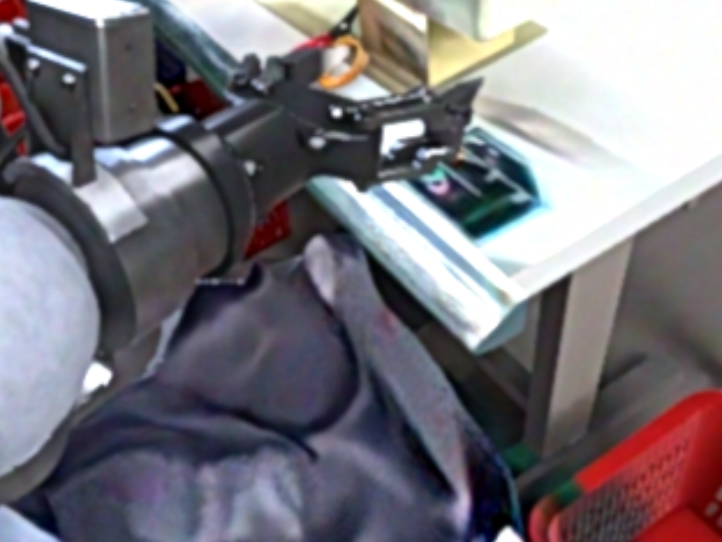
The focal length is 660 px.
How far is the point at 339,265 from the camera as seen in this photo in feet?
2.083

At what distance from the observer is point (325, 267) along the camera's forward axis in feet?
2.139

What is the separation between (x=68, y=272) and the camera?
198mm

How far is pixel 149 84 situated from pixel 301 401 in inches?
17.98

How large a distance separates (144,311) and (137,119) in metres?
0.067

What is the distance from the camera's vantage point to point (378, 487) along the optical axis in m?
0.563

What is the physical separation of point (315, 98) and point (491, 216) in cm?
28.4

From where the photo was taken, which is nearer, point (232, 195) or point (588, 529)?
point (232, 195)

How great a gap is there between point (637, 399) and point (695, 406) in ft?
0.873

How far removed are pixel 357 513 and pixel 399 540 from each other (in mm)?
37

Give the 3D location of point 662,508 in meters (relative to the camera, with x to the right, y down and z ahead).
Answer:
(0.428, 0.346, 1.118)

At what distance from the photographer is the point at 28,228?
192mm

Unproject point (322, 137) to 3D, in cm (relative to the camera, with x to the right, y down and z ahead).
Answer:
(-1.9, -6.1, 30.1)

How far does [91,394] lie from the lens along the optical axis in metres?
0.248

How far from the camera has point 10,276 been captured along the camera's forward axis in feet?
0.578

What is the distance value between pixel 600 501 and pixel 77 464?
0.666m

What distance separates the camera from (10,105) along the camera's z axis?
138.2 centimetres

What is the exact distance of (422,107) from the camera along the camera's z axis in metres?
0.310

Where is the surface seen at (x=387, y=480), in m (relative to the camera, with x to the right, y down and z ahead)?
(0.016, 0.169, 0.568)
